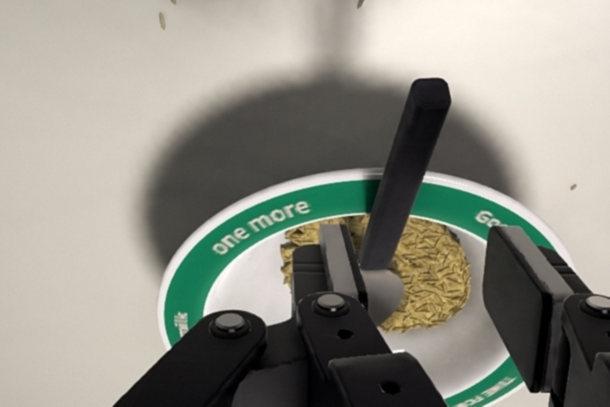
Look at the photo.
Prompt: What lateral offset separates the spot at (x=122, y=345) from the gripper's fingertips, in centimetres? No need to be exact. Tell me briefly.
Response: That's 12 centimeters to the left.

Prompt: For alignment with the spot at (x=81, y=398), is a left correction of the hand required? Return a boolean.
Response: true

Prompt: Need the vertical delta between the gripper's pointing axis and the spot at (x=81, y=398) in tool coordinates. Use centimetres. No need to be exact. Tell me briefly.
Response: Around 18 centimeters down, I think.

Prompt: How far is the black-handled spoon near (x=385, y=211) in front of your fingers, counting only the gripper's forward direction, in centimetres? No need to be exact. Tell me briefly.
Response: Estimated 4 centimeters.

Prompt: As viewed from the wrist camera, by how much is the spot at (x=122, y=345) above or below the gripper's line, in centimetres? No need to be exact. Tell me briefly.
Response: Nudge it 13 centimeters down.

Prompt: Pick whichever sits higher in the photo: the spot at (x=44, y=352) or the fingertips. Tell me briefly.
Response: The fingertips are higher in the photo.

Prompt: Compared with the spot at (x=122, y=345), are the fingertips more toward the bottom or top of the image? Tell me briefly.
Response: The fingertips are nearer the top of the image than the spot at (x=122, y=345).

